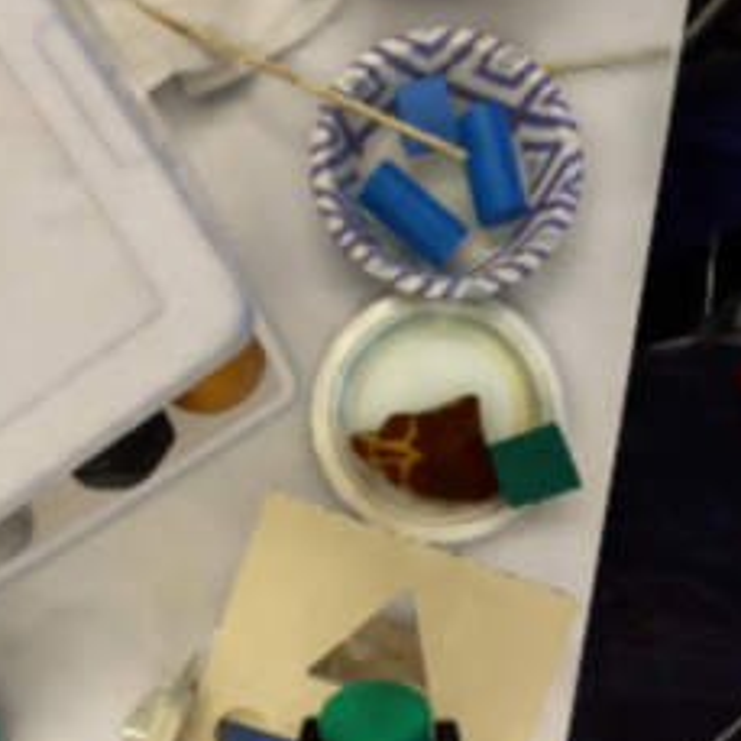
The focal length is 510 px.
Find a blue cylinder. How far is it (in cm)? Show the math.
Pixel: (428, 234)
Edge pixels: (369, 177), (452, 250)
Span in the image = sqrt((452 - 369)^2 + (250 - 177)^2) = 111 px
Actual span: about 6.1 cm
Distance from the camera = focal length * actual span / span in the image = 510 * 6.1 / 111 = 28.0 cm
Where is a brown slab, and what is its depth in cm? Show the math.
Pixel: (428, 438)
Edge pixels: (412, 414), (433, 498)
Span in the image = sqrt((433 - 412)^2 + (498 - 414)^2) = 87 px
Actual span: about 5.1 cm
Distance from the camera = focal length * actual span / span in the image = 510 * 5.1 / 87 = 29.9 cm
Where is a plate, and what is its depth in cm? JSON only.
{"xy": [364, 367], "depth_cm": 30.9}
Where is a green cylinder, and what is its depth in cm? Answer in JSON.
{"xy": [393, 716], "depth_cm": 13.0}
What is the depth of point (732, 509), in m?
1.100
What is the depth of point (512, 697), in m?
0.189
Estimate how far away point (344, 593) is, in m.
0.186
